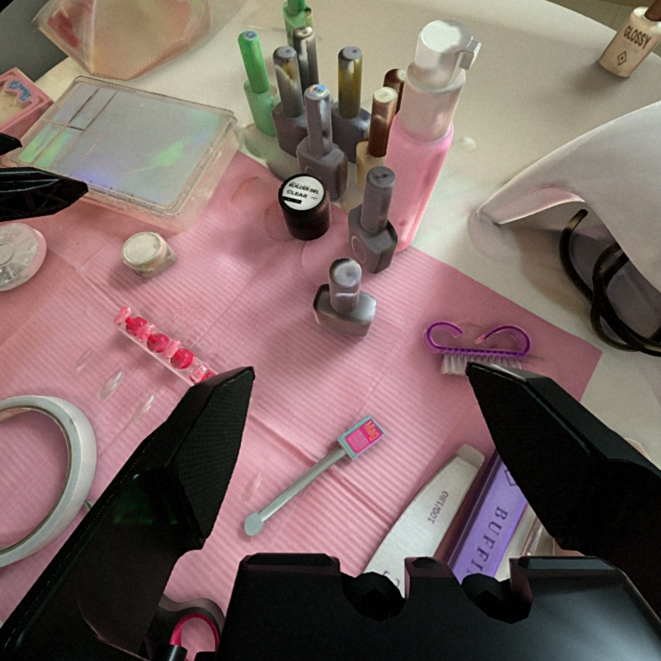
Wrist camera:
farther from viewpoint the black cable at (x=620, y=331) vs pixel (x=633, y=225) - the black cable at (x=620, y=331)
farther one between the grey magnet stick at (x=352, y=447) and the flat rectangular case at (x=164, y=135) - the flat rectangular case
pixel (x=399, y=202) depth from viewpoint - 17.2 cm
